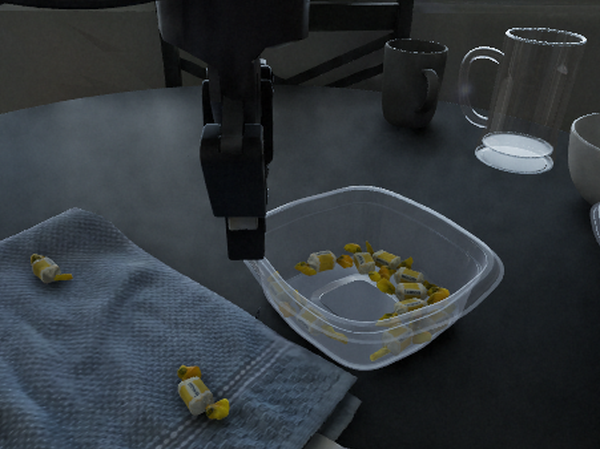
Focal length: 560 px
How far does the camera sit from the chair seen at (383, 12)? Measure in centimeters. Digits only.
101.3
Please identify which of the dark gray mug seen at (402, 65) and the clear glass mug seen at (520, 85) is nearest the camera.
clear glass mug
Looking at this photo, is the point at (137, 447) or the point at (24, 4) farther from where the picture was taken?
point at (137, 447)
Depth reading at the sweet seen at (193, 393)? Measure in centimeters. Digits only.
34.1
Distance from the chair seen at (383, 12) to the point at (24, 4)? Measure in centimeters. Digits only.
94.5
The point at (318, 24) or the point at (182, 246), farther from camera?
point at (318, 24)
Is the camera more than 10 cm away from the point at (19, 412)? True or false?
true
